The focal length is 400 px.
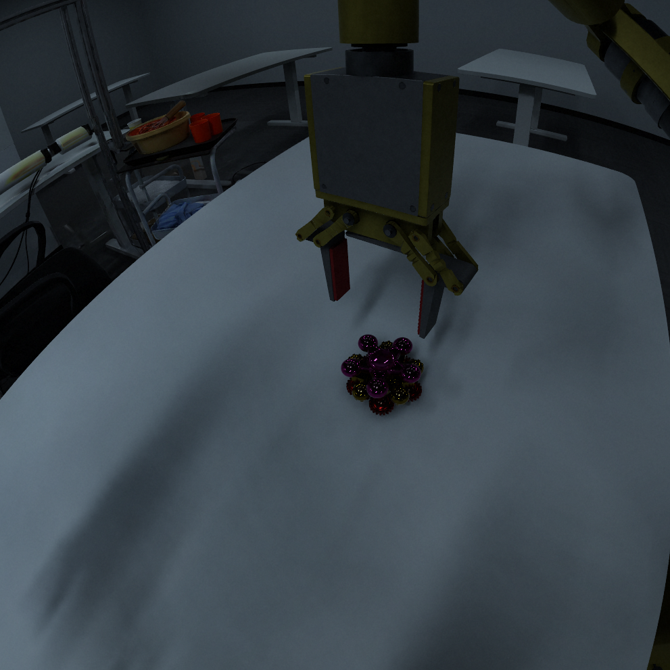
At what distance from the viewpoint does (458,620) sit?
236 millimetres

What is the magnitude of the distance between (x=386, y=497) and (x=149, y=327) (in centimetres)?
37.3

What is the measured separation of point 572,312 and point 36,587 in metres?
0.679

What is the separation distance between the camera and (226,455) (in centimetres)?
36.0

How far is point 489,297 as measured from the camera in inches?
18.41

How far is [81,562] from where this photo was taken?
0.945 ft

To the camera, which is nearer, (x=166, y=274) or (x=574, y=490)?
(x=574, y=490)

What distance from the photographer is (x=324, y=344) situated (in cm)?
44.4

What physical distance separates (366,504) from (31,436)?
416mm

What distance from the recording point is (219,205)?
28.24 inches

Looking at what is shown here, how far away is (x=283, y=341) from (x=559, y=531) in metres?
0.343

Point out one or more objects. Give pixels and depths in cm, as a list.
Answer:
- tan basin (174, 134): 126.2 cm
- trolley (155, 232): 148.4 cm
- purple fidget spinner (371, 365): 36.5 cm

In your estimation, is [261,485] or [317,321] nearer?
[261,485]

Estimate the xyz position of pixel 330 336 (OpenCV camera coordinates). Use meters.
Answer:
(-0.005, 0.002, 0.451)

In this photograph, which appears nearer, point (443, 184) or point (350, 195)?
point (443, 184)

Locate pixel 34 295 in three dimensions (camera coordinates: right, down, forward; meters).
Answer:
(-0.806, -0.110, 0.864)

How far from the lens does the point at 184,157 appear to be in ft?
4.137

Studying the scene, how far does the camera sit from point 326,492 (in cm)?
32.6
